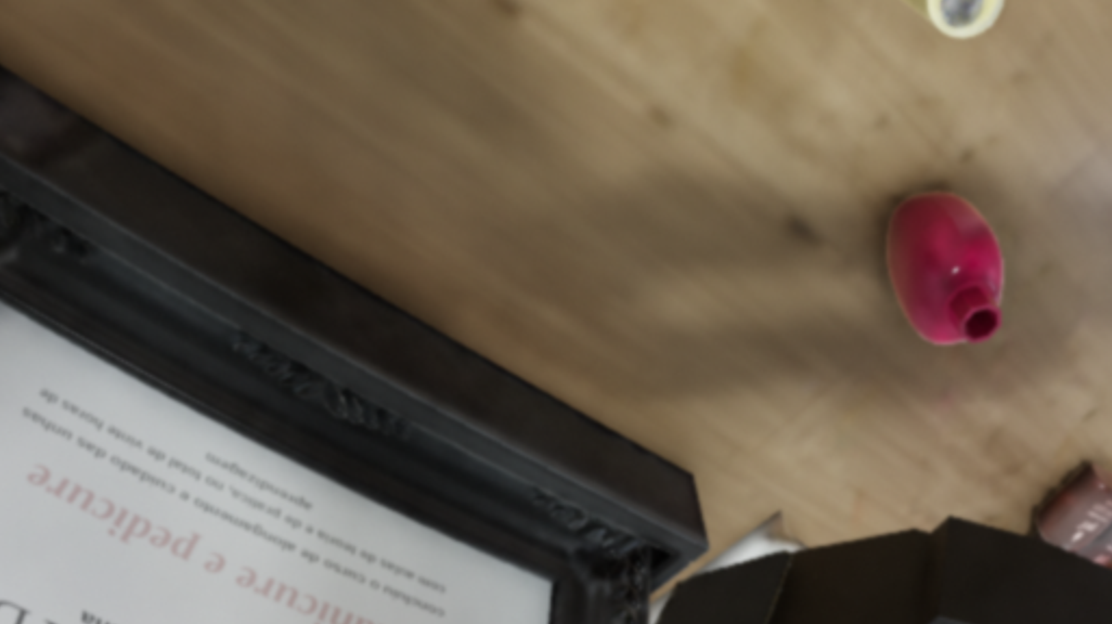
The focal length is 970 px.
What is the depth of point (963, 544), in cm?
12.5
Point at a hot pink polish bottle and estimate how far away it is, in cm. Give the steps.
Pixel: (937, 300)
Edge pixels: (945, 193), (945, 344)
Span in the image = 344 - 193 = 151 px
Actual span ≈ 4.4 cm
Distance from the camera = focal length * actual span / span in the image = 970 * 4.4 / 151 = 28.3 cm
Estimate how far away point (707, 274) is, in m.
0.291
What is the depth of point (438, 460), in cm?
27.9
